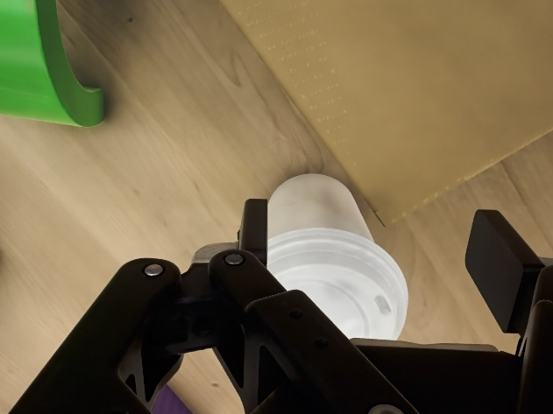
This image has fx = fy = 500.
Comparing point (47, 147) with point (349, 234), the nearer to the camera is point (349, 234).
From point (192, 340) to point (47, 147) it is 21.7 centimeters.
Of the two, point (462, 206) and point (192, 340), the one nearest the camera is point (192, 340).
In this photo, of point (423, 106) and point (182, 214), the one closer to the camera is point (423, 106).
